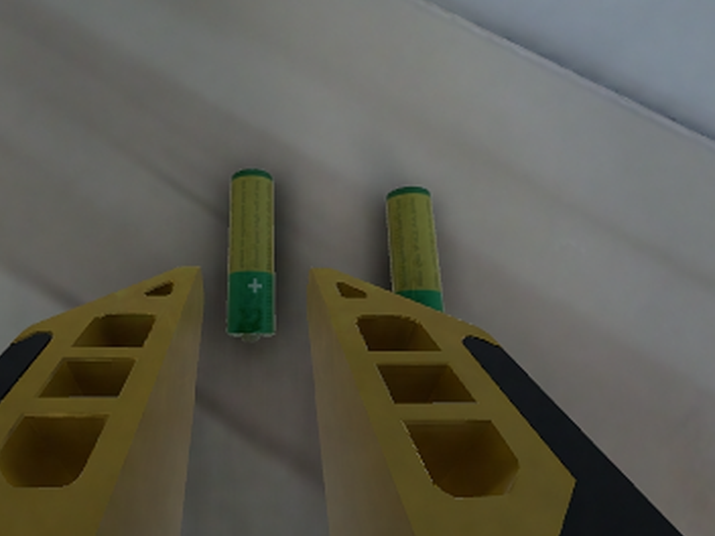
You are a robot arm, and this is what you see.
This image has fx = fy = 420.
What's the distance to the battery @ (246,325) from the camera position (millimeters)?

110 mm

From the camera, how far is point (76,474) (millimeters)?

62 mm

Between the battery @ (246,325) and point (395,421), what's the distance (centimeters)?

6.2 cm

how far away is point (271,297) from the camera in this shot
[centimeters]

11.6 cm

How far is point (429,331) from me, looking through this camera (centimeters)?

7.7 cm

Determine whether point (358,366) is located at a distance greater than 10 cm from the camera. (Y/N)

N

